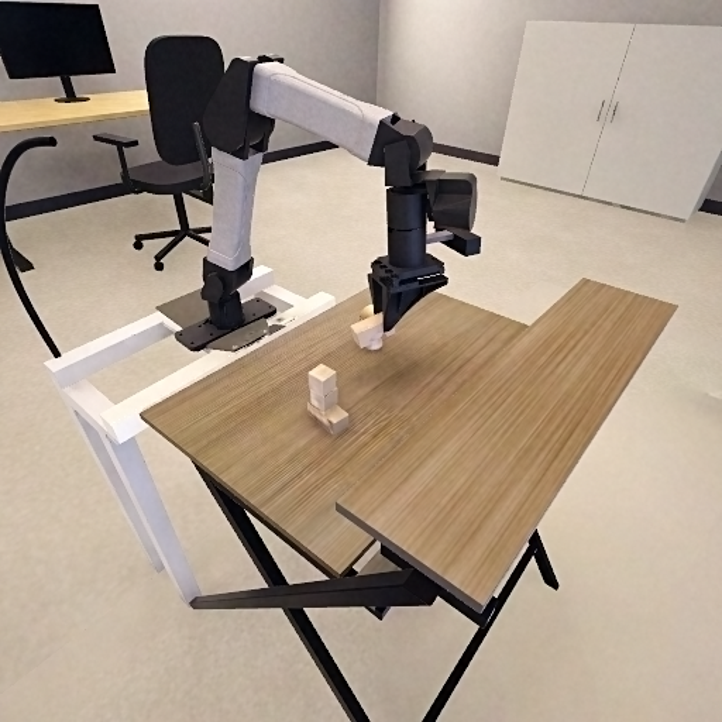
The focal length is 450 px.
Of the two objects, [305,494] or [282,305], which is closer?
[305,494]

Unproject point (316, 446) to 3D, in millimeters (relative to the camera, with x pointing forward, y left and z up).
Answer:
(645, 63, -122)

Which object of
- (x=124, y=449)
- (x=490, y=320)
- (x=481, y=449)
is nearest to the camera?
(x=481, y=449)

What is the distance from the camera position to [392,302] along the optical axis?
0.68 m

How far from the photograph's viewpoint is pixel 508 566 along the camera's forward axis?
37.7cm

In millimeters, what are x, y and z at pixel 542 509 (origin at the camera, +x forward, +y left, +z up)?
(421, -168, -138)

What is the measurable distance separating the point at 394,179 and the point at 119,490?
882 millimetres

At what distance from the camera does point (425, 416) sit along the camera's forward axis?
698mm

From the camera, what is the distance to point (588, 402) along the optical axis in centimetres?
54.0

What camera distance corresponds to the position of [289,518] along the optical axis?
0.55 meters

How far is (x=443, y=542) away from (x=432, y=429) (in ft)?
0.44

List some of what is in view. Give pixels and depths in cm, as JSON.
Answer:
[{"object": "wooden base block", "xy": [334, 419], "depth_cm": 65.5}, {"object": "light wooden block", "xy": [320, 382], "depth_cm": 63.6}]

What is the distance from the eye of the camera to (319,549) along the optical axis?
0.52 meters

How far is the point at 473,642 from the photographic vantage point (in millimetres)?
995

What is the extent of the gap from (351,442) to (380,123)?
0.42m

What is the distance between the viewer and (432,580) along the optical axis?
0.38 metres

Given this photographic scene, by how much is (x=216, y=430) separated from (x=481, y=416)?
0.38 metres

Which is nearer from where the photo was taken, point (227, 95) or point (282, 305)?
point (227, 95)
